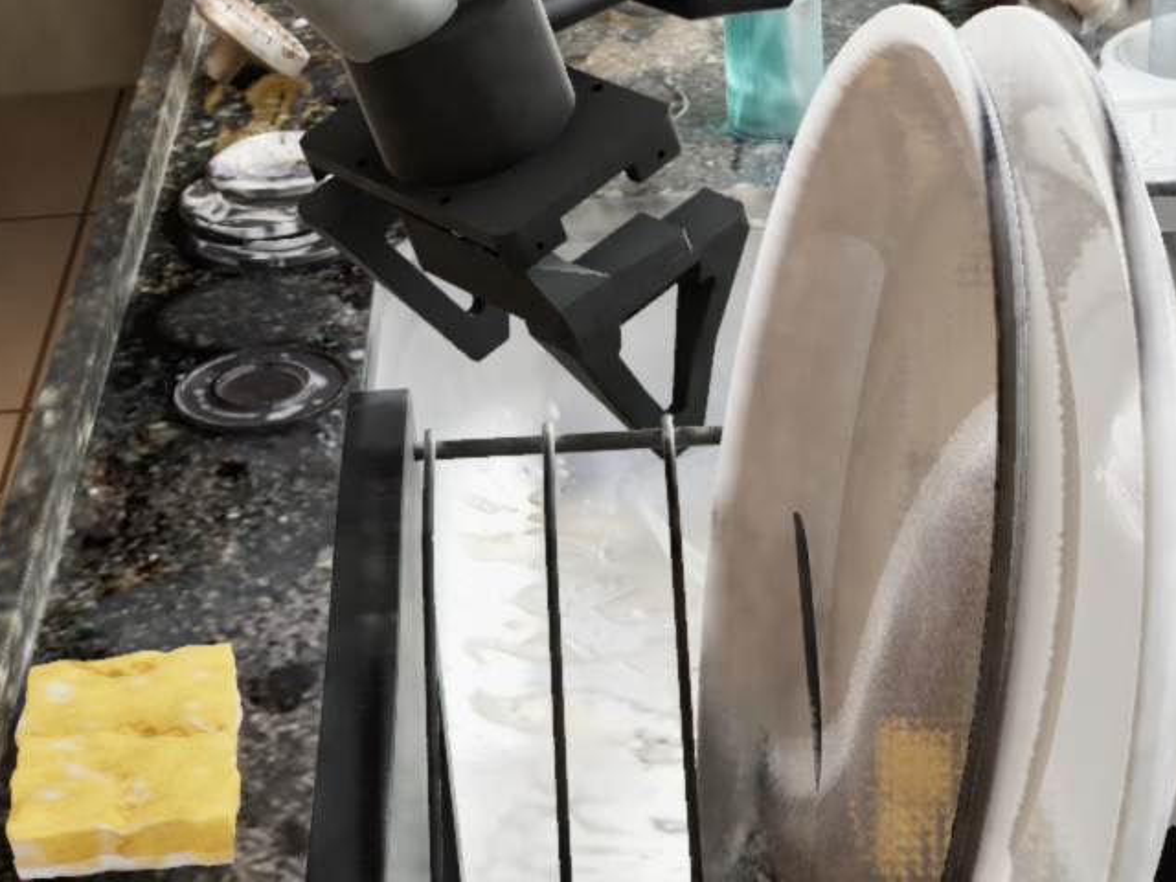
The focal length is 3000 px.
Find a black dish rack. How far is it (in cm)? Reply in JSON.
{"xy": [370, 726], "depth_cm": 56.4}
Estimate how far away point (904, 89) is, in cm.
57.1
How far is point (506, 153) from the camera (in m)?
0.820
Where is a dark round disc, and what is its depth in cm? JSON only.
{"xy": [261, 394], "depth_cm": 121.0}
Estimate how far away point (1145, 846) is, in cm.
46.2
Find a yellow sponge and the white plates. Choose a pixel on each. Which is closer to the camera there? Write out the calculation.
Yellow sponge: pixel (142, 759), depth ≈ 95.2 cm
White plates: pixel (914, 239), depth ≈ 59.1 cm
Comparison: 59.1 < 95.2
Closer: white plates
